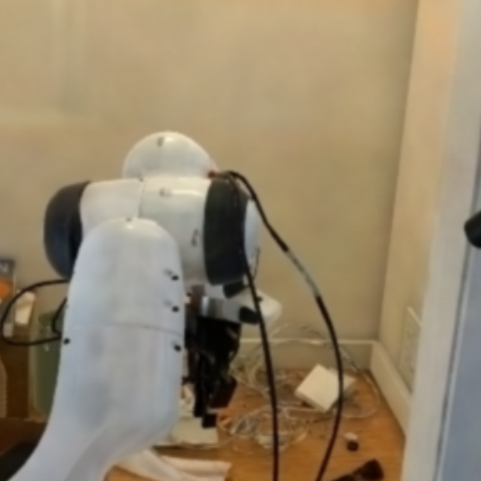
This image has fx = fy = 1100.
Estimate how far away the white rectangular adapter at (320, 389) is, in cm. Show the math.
Physical size ≈ 7.9 cm
Opposite edges: (306, 407), (333, 373)
Size in pixels = √((333 − 306)² + (407 − 373)²) = 43 px
Distance from the camera = focal length × physical size ÷ size in pixels = 1100 × 7.9 ÷ 43 = 202.1 cm
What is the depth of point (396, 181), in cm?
207.4
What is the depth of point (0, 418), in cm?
169.6
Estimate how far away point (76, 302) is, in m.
0.97
